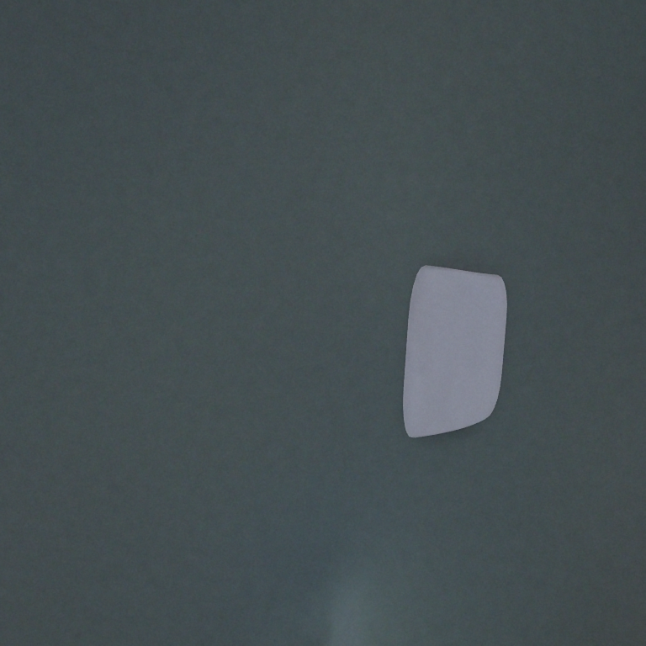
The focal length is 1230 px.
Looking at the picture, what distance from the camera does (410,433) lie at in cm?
31.5

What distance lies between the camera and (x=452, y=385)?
0.320m

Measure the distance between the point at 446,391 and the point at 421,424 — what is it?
11 millimetres

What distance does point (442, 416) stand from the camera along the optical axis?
320 mm

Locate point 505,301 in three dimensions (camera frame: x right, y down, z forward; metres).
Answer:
(0.050, -0.006, 0.336)

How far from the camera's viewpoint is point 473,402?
12.95 inches

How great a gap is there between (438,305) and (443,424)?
0.107 ft

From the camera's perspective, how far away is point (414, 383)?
312 mm

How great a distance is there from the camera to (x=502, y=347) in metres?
0.339

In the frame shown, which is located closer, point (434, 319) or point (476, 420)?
point (434, 319)

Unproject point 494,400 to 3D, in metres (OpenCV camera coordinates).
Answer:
(0.047, 0.022, 0.340)

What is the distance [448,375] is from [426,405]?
10 mm

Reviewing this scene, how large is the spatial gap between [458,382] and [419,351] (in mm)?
18

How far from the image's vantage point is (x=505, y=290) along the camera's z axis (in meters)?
0.336

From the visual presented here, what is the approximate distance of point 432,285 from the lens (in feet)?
1.015

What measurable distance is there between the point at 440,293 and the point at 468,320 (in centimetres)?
1.4

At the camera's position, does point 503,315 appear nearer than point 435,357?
No

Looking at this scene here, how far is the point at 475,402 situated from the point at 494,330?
20 mm

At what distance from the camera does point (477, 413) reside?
332 millimetres

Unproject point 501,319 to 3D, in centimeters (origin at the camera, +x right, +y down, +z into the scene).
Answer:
(4.9, -0.1, 33.5)
